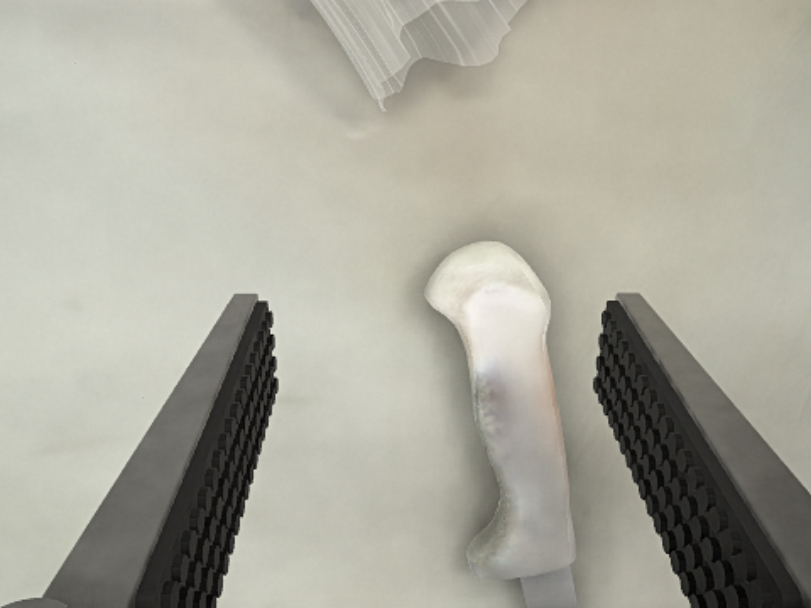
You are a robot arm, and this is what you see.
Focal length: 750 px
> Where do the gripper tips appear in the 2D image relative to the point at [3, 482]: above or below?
Above.
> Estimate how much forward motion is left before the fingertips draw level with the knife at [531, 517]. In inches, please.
About 3.2 in.
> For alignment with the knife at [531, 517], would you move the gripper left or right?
Right.
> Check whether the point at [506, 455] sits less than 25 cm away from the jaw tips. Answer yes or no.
Yes.
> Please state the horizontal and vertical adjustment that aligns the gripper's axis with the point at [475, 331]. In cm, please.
1.9 cm to the right, 4.8 cm down.
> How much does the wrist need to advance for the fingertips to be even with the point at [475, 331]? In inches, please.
About 3.7 in.
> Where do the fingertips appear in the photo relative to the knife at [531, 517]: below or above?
Above.
